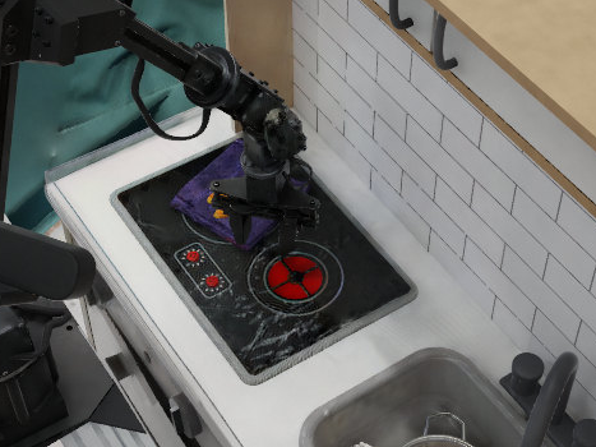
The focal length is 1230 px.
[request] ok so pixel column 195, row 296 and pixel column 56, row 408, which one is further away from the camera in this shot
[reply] pixel column 195, row 296
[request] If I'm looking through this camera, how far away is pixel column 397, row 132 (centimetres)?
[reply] 114.6
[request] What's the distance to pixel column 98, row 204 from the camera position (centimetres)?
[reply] 124.0
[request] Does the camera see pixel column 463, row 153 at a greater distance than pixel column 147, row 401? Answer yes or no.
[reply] No.
